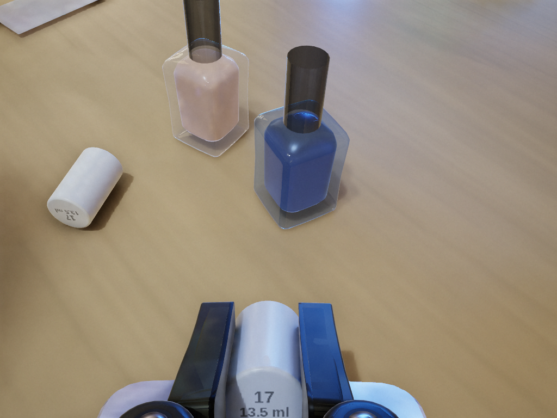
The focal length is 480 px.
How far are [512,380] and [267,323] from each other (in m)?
0.094

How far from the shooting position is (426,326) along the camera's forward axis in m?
0.163

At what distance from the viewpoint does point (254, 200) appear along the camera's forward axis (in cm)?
19.7

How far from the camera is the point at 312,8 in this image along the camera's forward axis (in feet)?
0.999

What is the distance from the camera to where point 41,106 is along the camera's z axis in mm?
230

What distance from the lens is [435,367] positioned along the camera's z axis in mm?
154

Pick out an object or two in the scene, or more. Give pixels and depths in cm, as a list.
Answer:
- blue nail polish bottle (311, 143): 16.1 cm
- pink small bottle (191, 72): 18.5 cm

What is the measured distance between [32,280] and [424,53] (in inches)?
9.06

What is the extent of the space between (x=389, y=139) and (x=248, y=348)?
0.153 metres

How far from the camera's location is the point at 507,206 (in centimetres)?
20.1

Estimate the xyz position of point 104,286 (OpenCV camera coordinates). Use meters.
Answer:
(-0.061, 0.027, 0.168)

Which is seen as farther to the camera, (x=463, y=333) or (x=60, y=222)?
(x=60, y=222)

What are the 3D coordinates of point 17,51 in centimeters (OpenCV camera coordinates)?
(-14.0, -8.4, 25.9)

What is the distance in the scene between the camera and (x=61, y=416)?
0.457 feet

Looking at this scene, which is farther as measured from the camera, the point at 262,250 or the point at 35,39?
the point at 35,39

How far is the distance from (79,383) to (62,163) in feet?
0.325

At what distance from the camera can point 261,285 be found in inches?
6.73
